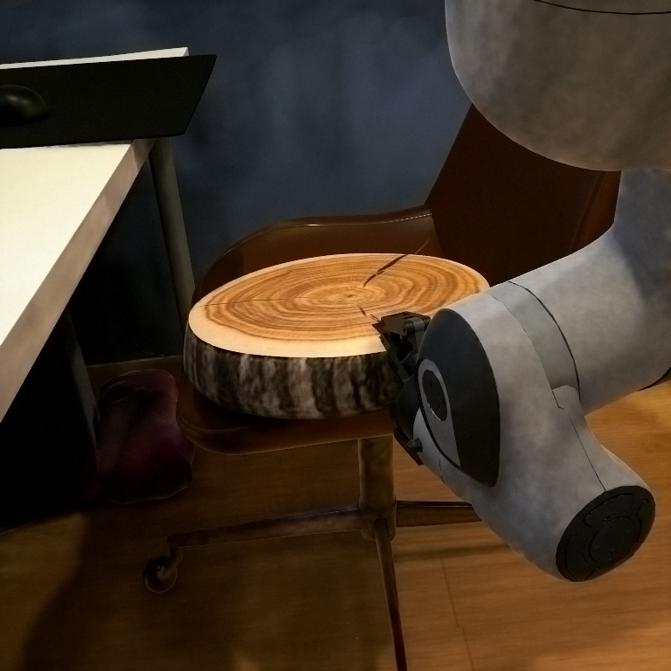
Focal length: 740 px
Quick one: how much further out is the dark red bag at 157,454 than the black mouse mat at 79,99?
0.379 metres
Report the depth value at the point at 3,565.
1.274 metres
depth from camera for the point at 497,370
0.409 metres
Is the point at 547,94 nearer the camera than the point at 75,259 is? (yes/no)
Yes
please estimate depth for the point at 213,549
1.275 metres
